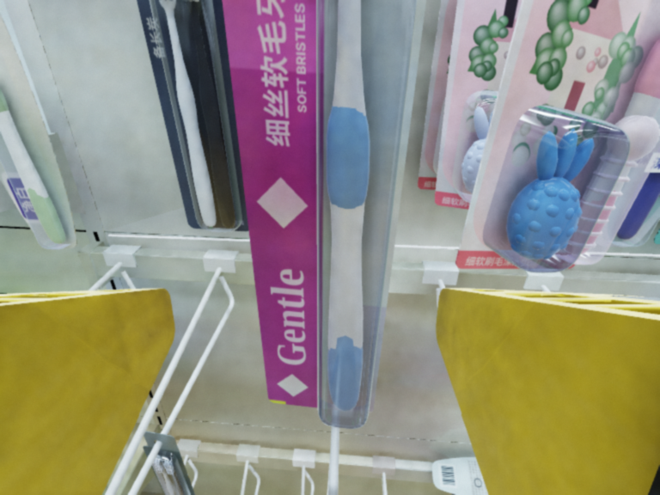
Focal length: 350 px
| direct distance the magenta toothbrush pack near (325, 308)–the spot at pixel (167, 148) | 27.8 cm |
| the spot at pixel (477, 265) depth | 16.2 cm |
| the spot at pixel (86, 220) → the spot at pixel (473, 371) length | 40.5 cm |
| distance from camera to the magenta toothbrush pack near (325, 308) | 10.6 cm |
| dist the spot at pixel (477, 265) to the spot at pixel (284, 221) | 10.1 cm |
